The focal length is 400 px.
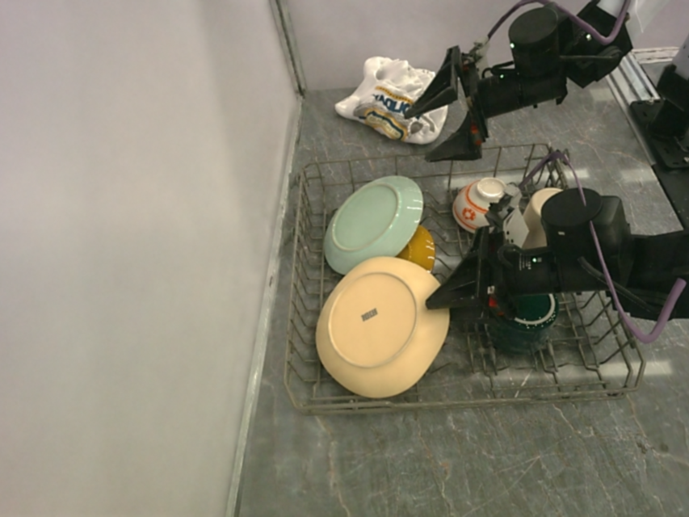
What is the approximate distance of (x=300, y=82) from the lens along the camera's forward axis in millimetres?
1027

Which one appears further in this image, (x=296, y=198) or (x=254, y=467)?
(x=296, y=198)

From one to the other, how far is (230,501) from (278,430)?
4.09 inches

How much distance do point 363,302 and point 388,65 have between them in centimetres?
55.8

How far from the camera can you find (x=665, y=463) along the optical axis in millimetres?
484

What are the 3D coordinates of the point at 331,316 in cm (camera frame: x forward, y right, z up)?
(58.5, -1.8, -8.3)

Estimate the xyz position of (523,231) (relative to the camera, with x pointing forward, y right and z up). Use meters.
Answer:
(0.530, 0.240, 0.037)

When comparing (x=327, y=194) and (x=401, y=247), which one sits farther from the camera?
(x=327, y=194)

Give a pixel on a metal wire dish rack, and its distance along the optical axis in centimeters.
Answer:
(300,215), 68.2 centimeters

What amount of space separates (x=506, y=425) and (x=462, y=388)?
73mm

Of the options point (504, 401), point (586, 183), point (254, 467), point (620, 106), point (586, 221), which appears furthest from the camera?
point (620, 106)

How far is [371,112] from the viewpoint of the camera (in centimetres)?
85.1

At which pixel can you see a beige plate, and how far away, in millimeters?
[381,335], 535 millimeters

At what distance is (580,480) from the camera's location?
1.601 ft

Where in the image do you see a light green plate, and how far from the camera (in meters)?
(366, 234), 0.647 meters

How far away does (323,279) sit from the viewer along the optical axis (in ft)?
2.281

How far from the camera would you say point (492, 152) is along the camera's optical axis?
0.817 metres

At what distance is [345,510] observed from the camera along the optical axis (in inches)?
20.07

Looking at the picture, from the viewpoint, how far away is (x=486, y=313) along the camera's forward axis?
502 millimetres

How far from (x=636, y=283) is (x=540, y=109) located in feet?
2.056
